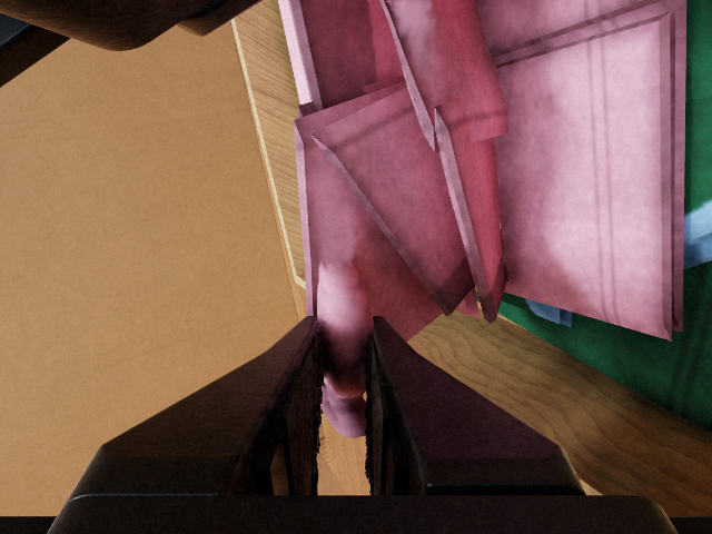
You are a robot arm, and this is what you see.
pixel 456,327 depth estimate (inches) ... 8.9
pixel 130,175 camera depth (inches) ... 17.6
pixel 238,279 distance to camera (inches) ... 21.2
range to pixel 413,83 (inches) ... 4.4
